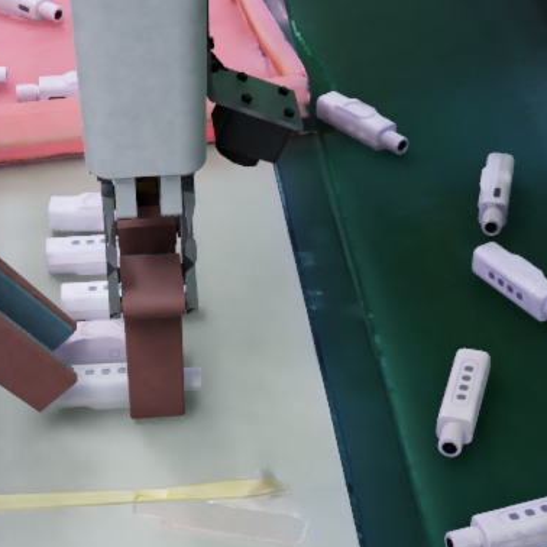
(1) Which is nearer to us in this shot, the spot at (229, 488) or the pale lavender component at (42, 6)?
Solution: the spot at (229, 488)
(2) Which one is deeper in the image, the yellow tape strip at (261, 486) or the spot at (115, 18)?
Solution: the yellow tape strip at (261, 486)
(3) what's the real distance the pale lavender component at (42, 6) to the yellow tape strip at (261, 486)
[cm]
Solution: 38.4 cm
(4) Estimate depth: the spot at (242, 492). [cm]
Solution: 60.1 cm
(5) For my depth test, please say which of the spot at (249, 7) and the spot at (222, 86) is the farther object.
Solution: the spot at (249, 7)
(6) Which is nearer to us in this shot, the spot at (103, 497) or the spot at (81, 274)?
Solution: the spot at (103, 497)
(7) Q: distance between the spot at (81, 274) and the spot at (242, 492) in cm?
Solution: 16.0 cm
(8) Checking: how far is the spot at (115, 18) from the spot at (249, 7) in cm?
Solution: 39.0 cm
